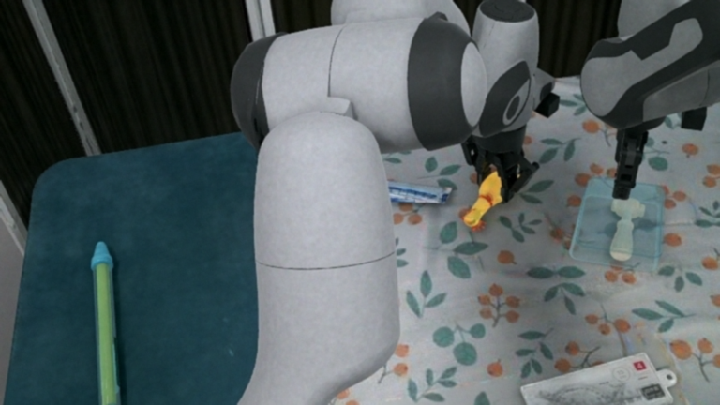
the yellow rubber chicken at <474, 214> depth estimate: 129.6 cm
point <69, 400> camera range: 117.1 cm
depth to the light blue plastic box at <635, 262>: 123.7 cm
